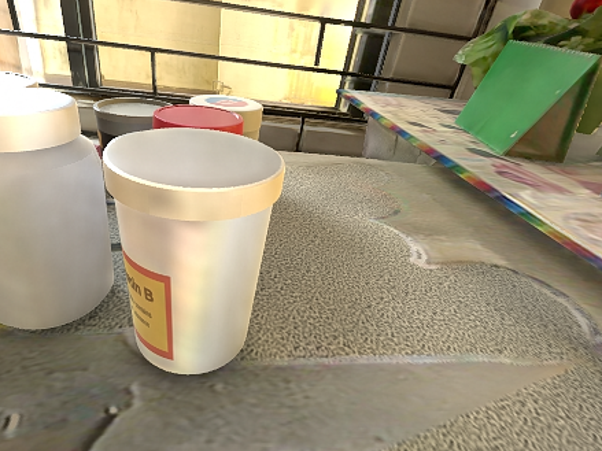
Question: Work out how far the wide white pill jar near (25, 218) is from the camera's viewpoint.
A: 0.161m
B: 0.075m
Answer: A

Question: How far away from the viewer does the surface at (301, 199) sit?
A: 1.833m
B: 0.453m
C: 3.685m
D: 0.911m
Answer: B

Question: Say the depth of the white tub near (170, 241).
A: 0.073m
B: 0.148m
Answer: B

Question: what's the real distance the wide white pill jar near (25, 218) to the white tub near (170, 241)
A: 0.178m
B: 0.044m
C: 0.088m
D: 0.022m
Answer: C

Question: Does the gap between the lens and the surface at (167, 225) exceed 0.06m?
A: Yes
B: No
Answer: A

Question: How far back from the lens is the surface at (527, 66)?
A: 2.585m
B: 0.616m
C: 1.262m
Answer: B

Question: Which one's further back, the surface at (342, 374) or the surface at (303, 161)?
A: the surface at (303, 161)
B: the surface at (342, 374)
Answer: A

